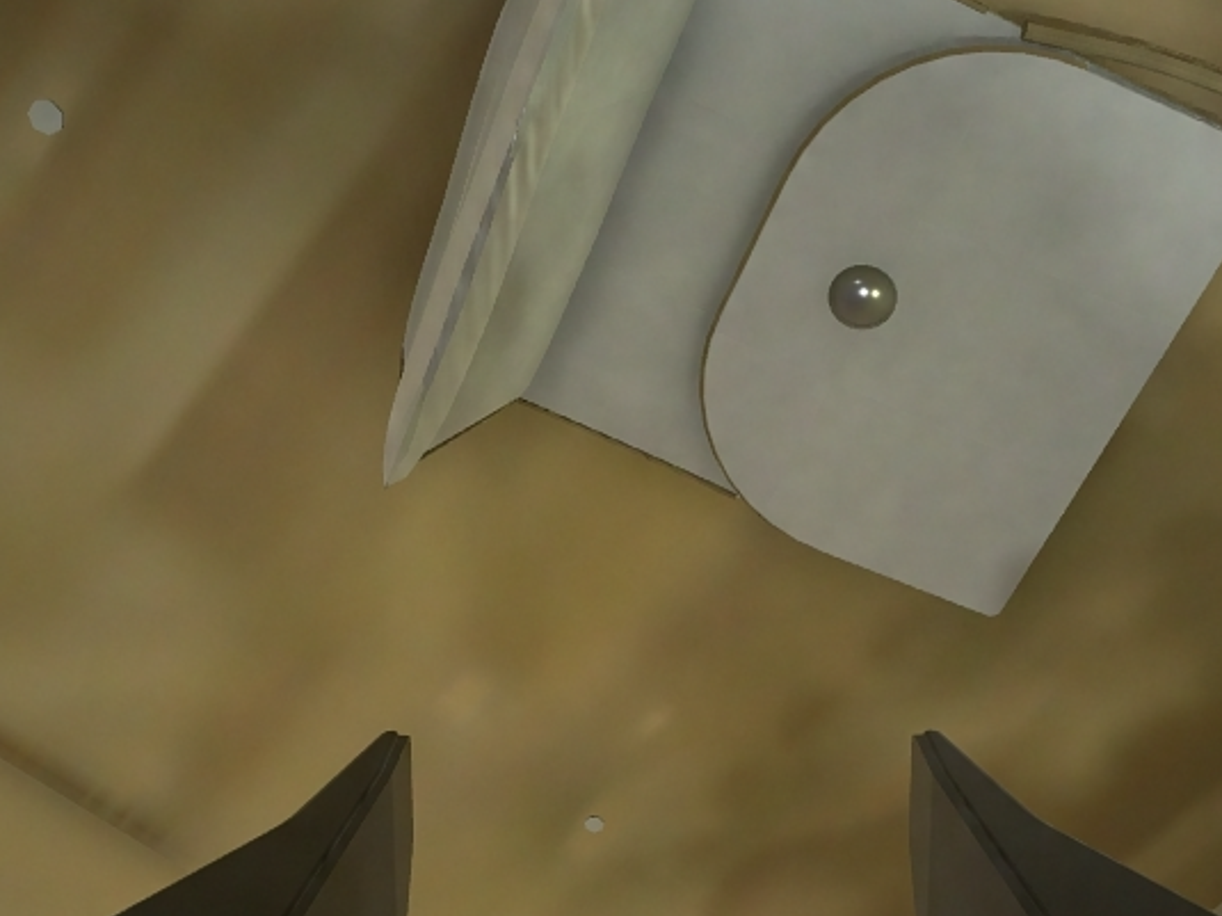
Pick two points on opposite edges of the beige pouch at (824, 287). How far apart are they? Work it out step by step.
Actual size ≈ 11.6 cm
Edge pixels: (459, 143), (1130, 408)
Apparent size = √((1130 - 459)² + (408 - 143)²) = 721 px
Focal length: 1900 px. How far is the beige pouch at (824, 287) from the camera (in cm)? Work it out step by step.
Distance = focal length · actual size / apparent size = 1900 · 11.6 / 721 = 30.6 cm
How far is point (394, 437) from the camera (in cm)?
28.9
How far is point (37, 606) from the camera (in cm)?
36.2
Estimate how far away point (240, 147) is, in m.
0.310
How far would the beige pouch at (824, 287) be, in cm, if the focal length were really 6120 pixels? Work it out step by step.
Distance = focal length · actual size / apparent size = 6120 · 11.6 / 721 = 98.5 cm
